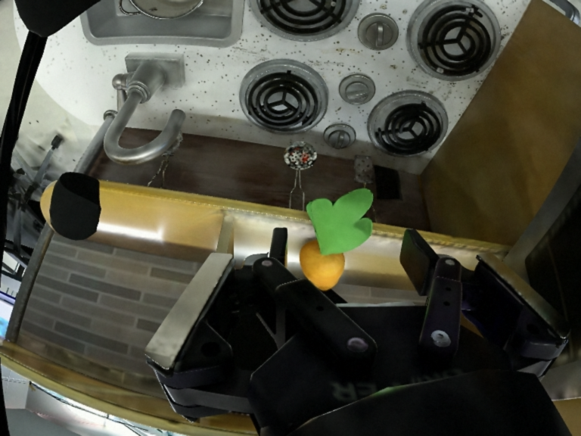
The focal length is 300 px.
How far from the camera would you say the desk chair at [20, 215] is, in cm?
It's roughly 101.2 centimetres from the lens.

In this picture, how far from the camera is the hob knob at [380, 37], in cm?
I'd estimate 30.6 centimetres.

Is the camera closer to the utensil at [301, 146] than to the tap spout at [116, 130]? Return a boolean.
false

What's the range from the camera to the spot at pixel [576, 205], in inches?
Approximately 5.5 inches.

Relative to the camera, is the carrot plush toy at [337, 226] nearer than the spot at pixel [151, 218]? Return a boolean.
true

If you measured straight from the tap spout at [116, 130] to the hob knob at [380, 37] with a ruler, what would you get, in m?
~0.336 metres

